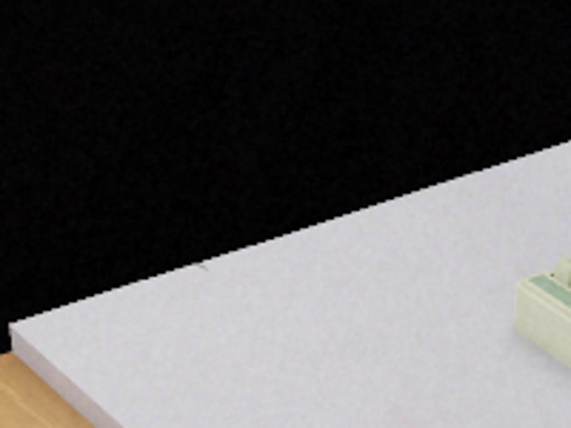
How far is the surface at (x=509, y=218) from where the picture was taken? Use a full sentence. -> The distance from the camera to the surface at (x=509, y=218) is 291 cm.
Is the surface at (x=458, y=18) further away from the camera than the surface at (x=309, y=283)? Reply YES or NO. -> YES
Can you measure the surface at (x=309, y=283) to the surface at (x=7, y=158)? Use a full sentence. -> Measured in 3D, the distance from the surface at (x=309, y=283) to the surface at (x=7, y=158) is 111 cm.
